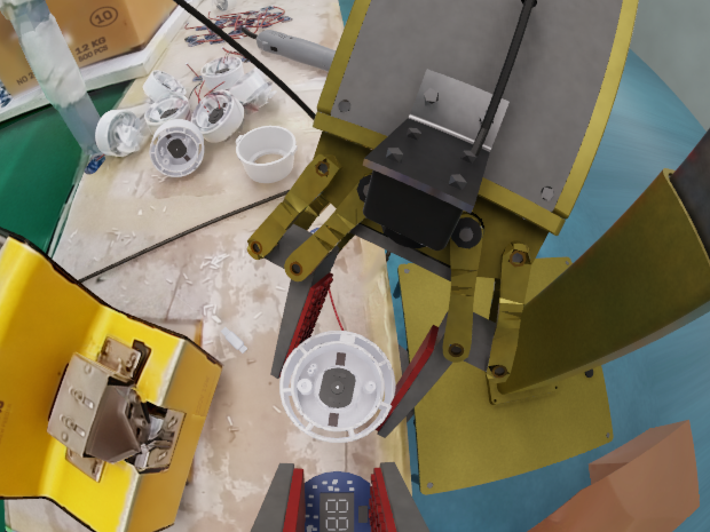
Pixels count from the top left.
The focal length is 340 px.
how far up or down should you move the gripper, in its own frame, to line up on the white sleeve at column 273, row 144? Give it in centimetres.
Up: 19.1cm.

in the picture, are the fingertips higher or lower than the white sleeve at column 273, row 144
Lower.

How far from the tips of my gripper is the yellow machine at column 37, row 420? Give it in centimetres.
14.5cm.

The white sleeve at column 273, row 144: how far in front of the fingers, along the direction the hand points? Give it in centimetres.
22.7cm.

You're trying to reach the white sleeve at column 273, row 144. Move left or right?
Left.

